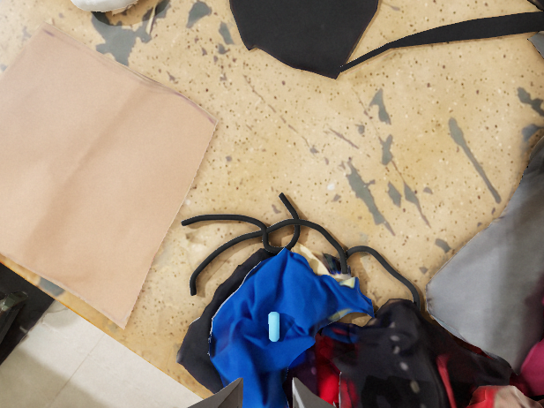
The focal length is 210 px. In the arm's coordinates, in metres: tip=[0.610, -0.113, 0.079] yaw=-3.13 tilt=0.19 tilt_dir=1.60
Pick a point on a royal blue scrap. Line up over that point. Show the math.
Royal blue scrap: pixel (292, 297)
Spot straight below the gripper: (271, 321)
Error right in the image ≈ 0.019 m
Error up in the image ≈ 0.016 m
Image right, in the arm's axes = (cos(yaw), sin(yaw)) = (cos(-3.13), sin(-3.13)) = (-1.000, -0.012)
Image up, in the arm's axes = (-sin(yaw), cos(yaw)) = (0.012, -1.000)
Move = error right × image right + error up × image up = 0.019 × (-1.000, -0.012) + 0.016 × (0.012, -1.000) = (-0.019, -0.016) m
Goal = tip + move = (0.610, -0.113) + (-0.019, -0.016) = (0.591, -0.129) m
Distance to move = √((-0.019)² + (-0.016)²) = 0.025 m
Lined up already (within 0.02 m)? 0.025 ≥ 0.02, so no
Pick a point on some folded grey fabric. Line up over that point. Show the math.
Folded grey fabric: pixel (506, 289)
Spot straight below the gripper: (271, 321)
Error right in the image ≈ 0.210 m
Error up in the image ≈ 0.034 m
Image right, in the arm's axes = (cos(yaw), sin(yaw)) = (cos(-3.13), sin(-3.13)) = (-1.000, -0.012)
Image up, in the arm's axes = (-sin(yaw), cos(yaw)) = (0.012, -1.000)
Move = error right × image right + error up × image up = 0.210 × (-1.000, -0.012) + 0.034 × (0.012, -1.000) = (-0.210, -0.037) m
Goal = tip + move = (0.610, -0.113) + (-0.210, -0.037) = (0.400, -0.150) m
Distance to move = √((-0.210)² + (-0.037)²) = 0.213 m
Lined up already (within 0.02 m)? 0.213 ≥ 0.02, so no
